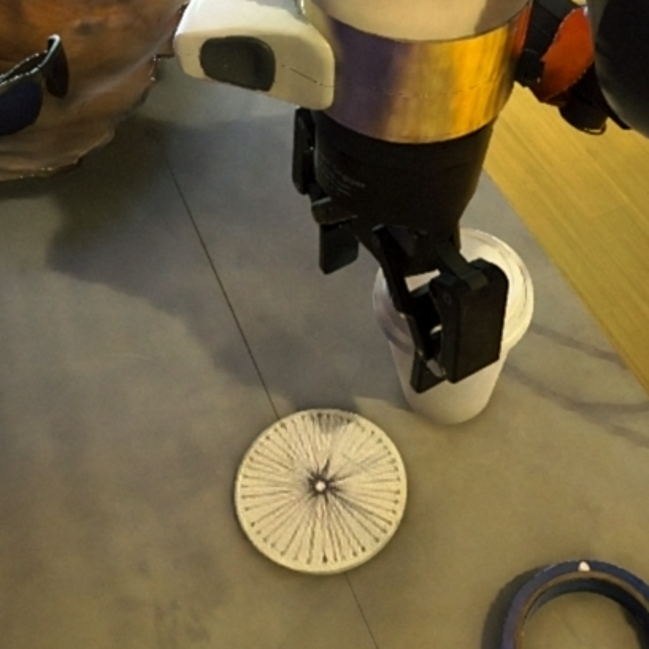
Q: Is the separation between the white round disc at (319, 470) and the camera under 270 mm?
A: no
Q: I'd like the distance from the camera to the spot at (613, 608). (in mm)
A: 525 mm
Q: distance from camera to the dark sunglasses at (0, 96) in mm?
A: 708 mm
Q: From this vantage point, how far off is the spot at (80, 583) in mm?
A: 561 mm
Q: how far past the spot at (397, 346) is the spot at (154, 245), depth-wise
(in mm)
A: 184 mm
